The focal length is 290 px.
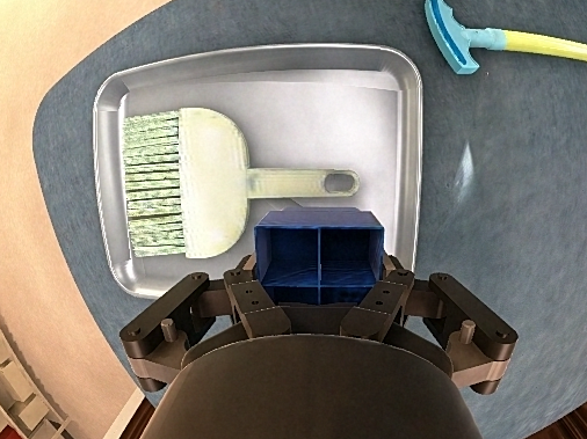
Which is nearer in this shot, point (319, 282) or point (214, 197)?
point (319, 282)

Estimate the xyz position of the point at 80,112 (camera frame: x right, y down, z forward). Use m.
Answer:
(-0.217, -0.105, 0.221)

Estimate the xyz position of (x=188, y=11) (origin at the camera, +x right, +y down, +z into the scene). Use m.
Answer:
(-0.095, -0.178, 0.191)

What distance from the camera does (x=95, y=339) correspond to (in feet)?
4.073

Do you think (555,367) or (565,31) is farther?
(555,367)

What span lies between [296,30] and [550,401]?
1.957 feet

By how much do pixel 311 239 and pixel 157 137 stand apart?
5.93 inches

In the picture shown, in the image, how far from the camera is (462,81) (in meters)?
0.183

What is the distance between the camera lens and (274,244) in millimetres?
178

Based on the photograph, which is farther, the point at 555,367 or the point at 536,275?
the point at 555,367

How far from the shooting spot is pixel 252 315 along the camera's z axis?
84 mm

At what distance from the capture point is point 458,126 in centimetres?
19.2

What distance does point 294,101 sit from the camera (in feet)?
0.661

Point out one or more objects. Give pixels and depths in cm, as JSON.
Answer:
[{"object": "hand brush", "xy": [215, 145], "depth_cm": 20.5}]

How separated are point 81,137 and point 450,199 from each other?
347 millimetres

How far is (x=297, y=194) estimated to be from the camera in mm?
207

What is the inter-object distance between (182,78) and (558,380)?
0.596 m

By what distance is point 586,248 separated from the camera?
0.649 feet
